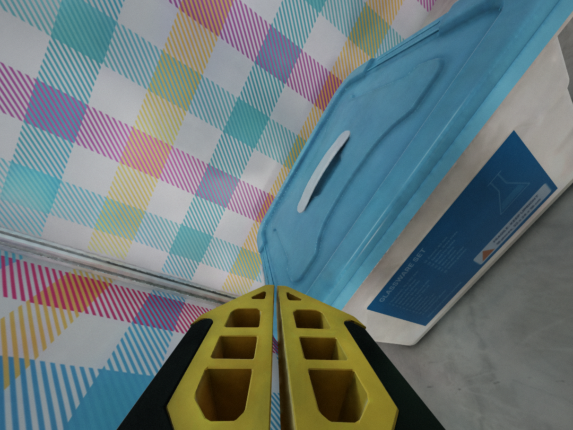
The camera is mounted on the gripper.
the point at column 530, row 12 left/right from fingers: 12.9 centimeters to the right
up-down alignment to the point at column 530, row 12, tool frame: 13.1 centimeters up
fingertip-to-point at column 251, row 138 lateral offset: 5.7 centimeters to the left
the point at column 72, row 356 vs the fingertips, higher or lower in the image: lower
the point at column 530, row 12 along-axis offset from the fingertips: 5.7 centimeters
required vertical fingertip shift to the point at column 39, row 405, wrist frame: 25.4 centimeters down
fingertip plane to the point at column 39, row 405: 5.1 centimeters
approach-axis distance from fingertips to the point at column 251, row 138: 42.4 centimeters
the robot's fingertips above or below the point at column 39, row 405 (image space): above
